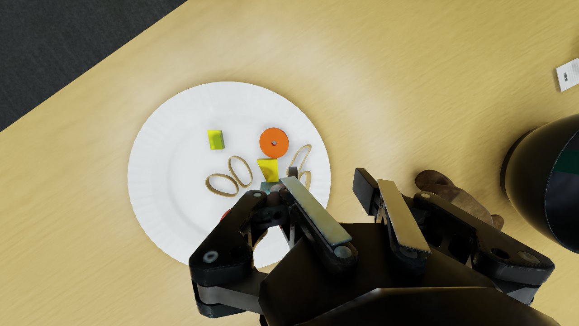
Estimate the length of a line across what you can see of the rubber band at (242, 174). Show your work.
Actual span ≈ 4.0 cm
Edges: (231, 156), (250, 185)
Apparent span = √((250 - 231)² + (185 - 156)²) = 35 px
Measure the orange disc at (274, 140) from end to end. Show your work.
Actual span ≈ 3.6 cm
Edges: (274, 127), (274, 158)
Apparent span = 158 - 127 = 31 px
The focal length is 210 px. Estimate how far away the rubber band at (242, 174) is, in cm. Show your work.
Distance from the camera = focal length × actual span / apparent span = 210 × 4.0 / 35 = 24.0 cm
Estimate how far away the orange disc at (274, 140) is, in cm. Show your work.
Distance from the camera = focal length × actual span / apparent span = 210 × 3.6 / 31 = 24.4 cm
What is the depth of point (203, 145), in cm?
24.3
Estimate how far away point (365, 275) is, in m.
0.073
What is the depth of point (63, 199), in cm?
24.1
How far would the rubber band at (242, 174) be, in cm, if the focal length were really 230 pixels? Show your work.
Distance from the camera = focal length × actual span / apparent span = 230 × 4.0 / 35 = 26.3 cm
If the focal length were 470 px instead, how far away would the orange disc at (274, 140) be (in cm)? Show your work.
Distance from the camera = focal length × actual span / apparent span = 470 × 3.6 / 31 = 54.6 cm
